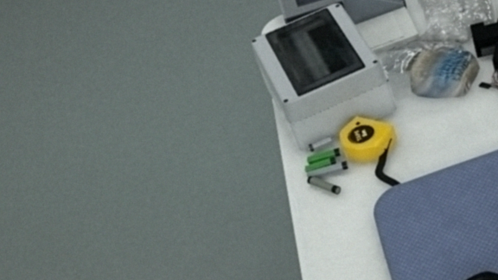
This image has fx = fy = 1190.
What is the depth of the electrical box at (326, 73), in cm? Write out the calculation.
True span ≈ 15.2 cm
Endpoints: (272, 97), (374, 52)
Apparent span = √((374 − 272)² + (97 − 52)²) = 111 px
Depth = focal length × true span ÷ apparent span = 1190 × 15.2 ÷ 111 = 163.0 cm
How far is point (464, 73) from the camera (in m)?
1.583
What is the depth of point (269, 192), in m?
2.709
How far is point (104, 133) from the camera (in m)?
3.068
